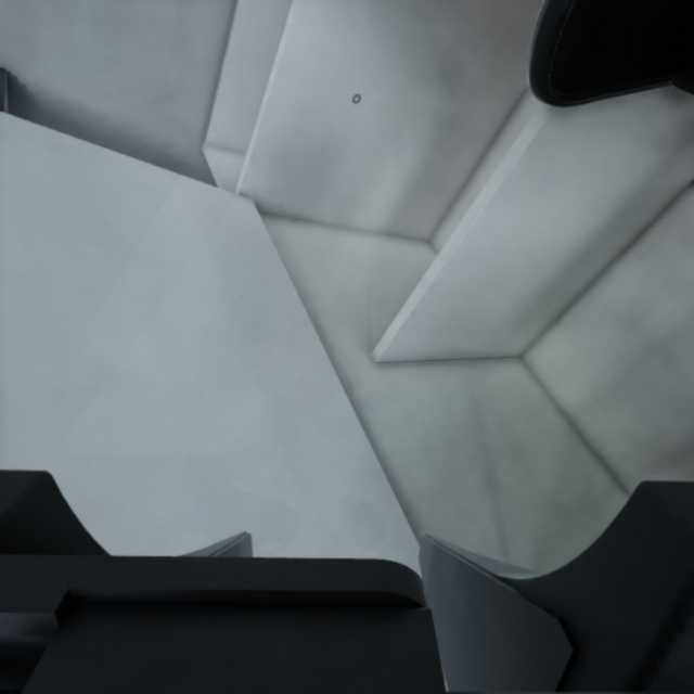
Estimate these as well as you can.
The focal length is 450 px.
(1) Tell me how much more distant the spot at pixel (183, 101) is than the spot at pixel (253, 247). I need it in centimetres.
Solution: 12.4
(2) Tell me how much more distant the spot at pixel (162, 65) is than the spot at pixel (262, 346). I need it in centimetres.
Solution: 18.2
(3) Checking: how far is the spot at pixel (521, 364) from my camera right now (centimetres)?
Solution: 55.7
